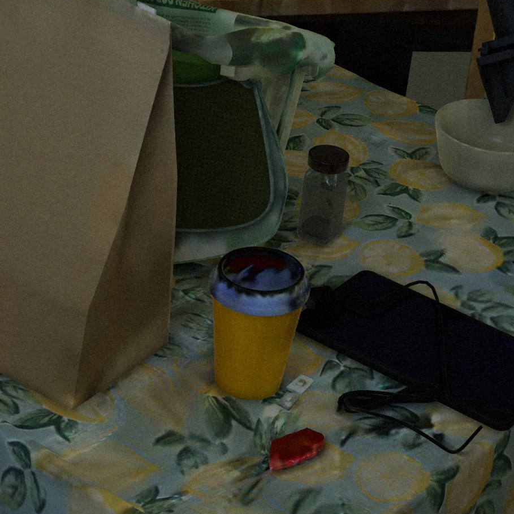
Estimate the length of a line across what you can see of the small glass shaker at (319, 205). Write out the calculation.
Actual span ≈ 5.1 cm
Edge pixels: (300, 203), (343, 209)
Span in pixels = √((343 - 300)² + (209 - 203)²) = 43 px
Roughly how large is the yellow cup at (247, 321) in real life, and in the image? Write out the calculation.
Actual span ≈ 14.7 cm
Edge pixels: (224, 392), (271, 248)
Span in pixels = √((271 - 224)² + (392 - 248)²) = 151 px
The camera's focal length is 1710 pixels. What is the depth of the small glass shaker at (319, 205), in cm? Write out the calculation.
Depth = focal length × actual span / span in pixels = 1710 × 5.1 / 43 = 202.8 cm
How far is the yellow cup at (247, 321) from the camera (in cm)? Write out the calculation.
Depth = focal length × actual span / span in pixels = 1710 × 14.7 / 151 = 166.5 cm
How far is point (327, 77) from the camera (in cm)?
232.1
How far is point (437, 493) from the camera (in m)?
1.585
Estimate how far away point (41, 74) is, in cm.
158.7
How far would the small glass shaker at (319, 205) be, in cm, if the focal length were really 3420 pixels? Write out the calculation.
Depth = focal length × actual span / span in pixels = 3420 × 5.1 / 43 = 405.6 cm
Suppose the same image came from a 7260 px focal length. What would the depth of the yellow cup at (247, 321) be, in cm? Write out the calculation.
Depth = focal length × actual span / span in pixels = 7260 × 14.7 / 151 = 706.8 cm
